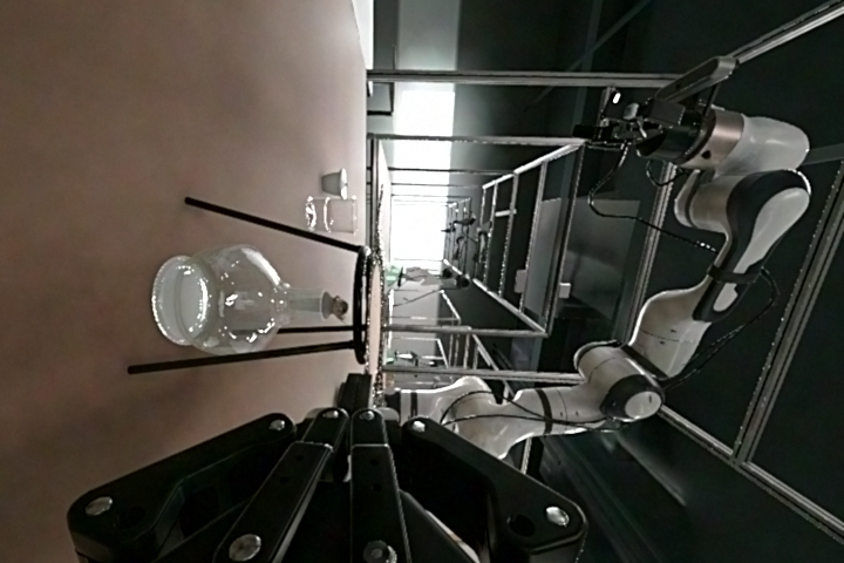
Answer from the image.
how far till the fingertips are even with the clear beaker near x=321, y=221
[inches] 14.9 inches.
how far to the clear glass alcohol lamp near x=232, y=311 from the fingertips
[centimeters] 8.8 centimeters.
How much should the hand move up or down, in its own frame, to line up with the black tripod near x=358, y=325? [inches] Up 1.0 inches.
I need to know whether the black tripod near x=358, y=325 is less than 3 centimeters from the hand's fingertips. No.
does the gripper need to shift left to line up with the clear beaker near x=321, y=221 Yes.
